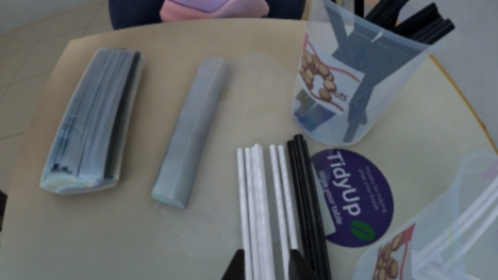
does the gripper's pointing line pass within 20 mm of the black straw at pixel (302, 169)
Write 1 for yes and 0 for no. 0
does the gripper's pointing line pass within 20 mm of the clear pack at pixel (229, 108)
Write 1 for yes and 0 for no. 0
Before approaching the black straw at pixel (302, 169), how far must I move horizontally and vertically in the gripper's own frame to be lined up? 4.1 cm to the right; 3.6 cm down
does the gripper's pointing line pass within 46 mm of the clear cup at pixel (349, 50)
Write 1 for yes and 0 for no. 0
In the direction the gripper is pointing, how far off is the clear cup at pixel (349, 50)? 12.7 cm
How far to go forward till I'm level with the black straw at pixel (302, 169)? 14.0 cm
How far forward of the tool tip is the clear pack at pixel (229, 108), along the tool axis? 22.4 cm
